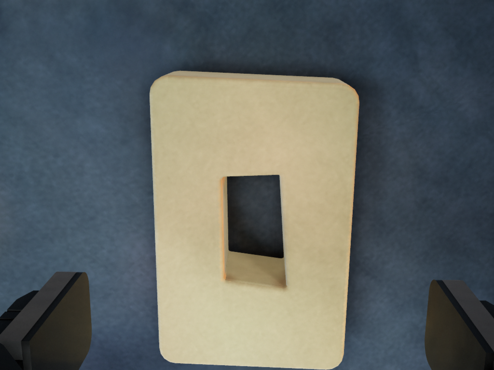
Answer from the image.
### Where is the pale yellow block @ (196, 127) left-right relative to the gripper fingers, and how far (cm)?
2.1 cm to the left

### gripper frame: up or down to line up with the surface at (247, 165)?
up

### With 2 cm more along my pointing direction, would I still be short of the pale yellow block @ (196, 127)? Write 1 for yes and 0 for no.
1

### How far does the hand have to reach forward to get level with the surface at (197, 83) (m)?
~0.046 m

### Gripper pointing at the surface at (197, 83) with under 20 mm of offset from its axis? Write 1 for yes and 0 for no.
0

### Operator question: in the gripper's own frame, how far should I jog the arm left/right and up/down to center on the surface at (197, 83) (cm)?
2.0 cm to the left, 5.3 cm up

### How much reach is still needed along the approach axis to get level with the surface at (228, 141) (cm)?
~4.6 cm

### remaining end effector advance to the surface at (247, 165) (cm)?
~4.6 cm

